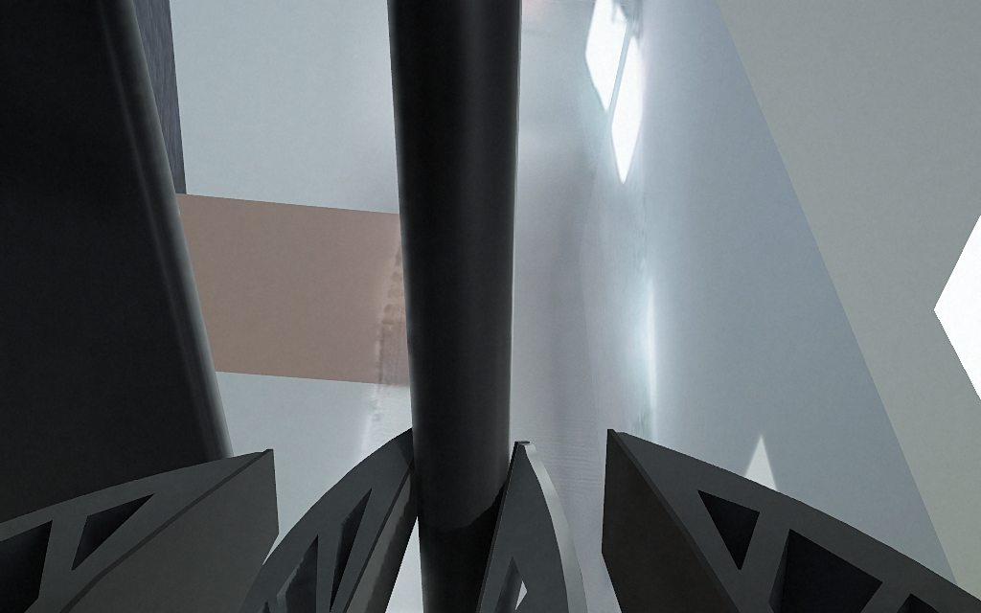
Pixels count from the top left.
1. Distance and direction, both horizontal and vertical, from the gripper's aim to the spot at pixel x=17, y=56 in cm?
5.5 centimetres left / 4.4 centimetres up
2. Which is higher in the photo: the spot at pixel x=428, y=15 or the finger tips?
the spot at pixel x=428, y=15
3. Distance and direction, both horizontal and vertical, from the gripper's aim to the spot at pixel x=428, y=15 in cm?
0.1 centimetres left / 4.9 centimetres up
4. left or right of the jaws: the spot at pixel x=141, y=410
left
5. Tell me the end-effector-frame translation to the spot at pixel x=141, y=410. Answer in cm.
5.3 centimetres left / 1.7 centimetres down / 5.7 centimetres forward
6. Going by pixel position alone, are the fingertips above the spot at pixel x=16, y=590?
yes
